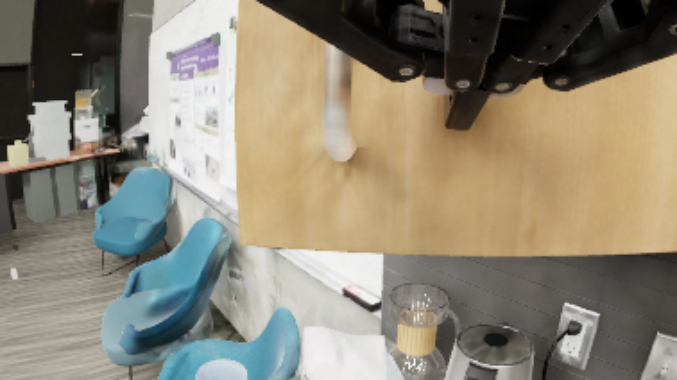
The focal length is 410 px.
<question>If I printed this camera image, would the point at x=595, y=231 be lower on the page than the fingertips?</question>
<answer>Yes.</answer>
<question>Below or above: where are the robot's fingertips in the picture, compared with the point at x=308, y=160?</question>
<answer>Above.</answer>
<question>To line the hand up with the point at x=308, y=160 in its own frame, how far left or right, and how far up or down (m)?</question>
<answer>Left 0.063m / down 0.018m.</answer>
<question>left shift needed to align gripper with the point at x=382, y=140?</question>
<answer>Yes.</answer>
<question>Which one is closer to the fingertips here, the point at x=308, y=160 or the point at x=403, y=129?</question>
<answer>The point at x=403, y=129.</answer>
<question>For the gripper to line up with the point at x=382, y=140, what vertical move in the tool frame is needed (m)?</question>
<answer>Down 0.011m.</answer>
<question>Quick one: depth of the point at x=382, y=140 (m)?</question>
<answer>Around 0.178m.</answer>
